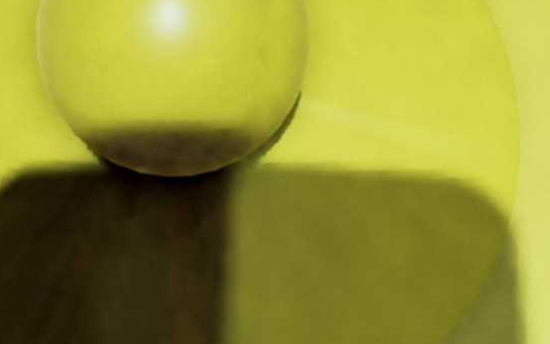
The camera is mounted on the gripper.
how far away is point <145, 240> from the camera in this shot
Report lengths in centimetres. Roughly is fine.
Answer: 8
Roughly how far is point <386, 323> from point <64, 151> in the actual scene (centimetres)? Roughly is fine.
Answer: 3
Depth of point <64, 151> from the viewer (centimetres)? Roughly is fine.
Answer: 9
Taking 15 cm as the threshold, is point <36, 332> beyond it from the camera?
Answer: No.
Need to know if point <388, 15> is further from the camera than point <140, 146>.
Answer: Yes.
